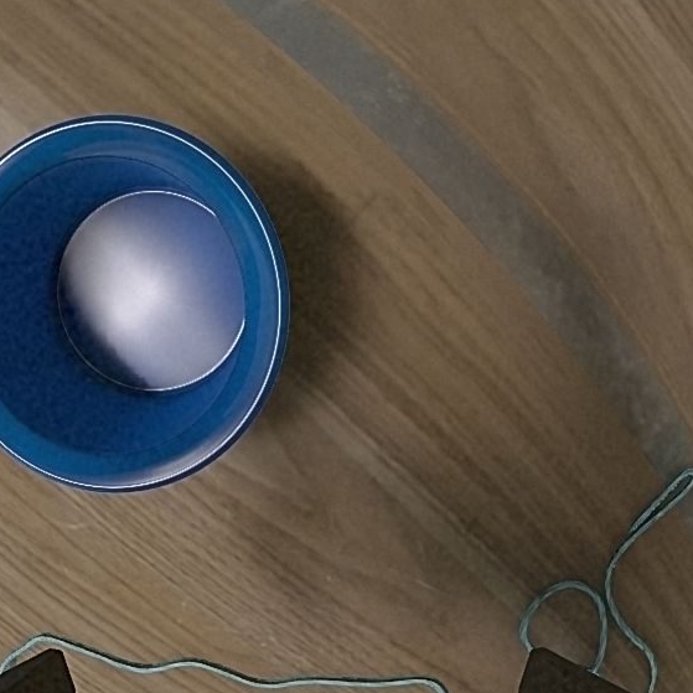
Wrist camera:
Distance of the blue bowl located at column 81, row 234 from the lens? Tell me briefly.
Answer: 13.7 centimeters, roughly.
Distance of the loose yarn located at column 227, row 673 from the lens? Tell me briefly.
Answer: 16.8 centimeters, roughly.
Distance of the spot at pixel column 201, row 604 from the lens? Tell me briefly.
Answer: 16.4 centimeters, roughly.
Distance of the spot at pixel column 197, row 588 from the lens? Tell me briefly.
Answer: 16.3 centimeters, roughly.
